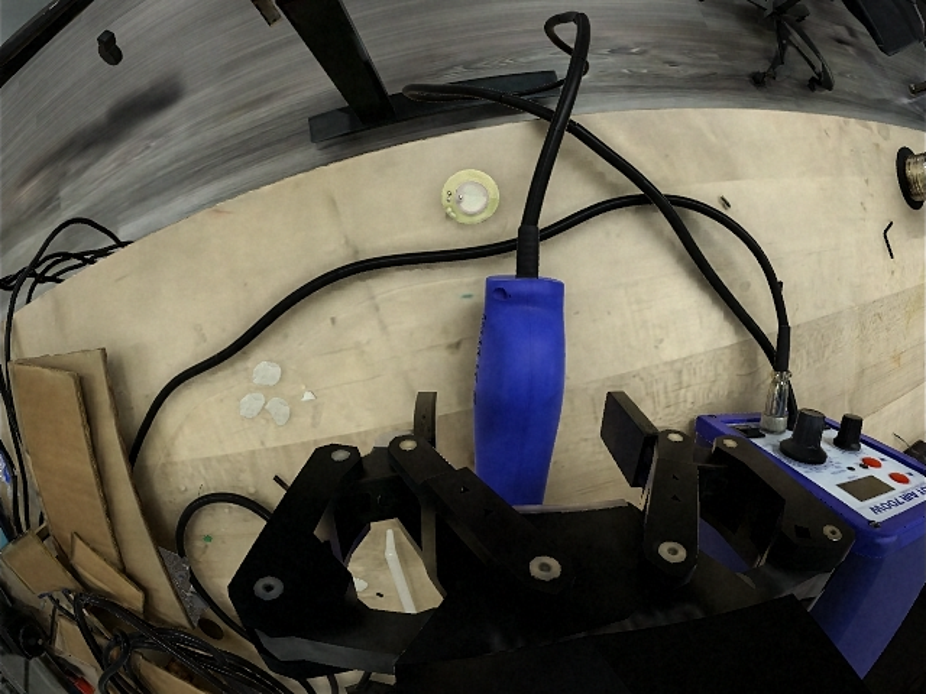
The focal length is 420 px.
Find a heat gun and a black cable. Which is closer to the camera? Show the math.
Heat gun: pixel (518, 378), depth ≈ 15.0 cm
Black cable: pixel (411, 90), depth ≈ 24.3 cm
Compare the depths: 15.0 < 24.3
Answer: heat gun
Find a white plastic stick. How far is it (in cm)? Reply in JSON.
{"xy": [394, 564], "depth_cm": 22.0}
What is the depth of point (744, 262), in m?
0.20
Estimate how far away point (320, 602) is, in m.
0.06
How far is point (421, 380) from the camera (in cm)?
20.8
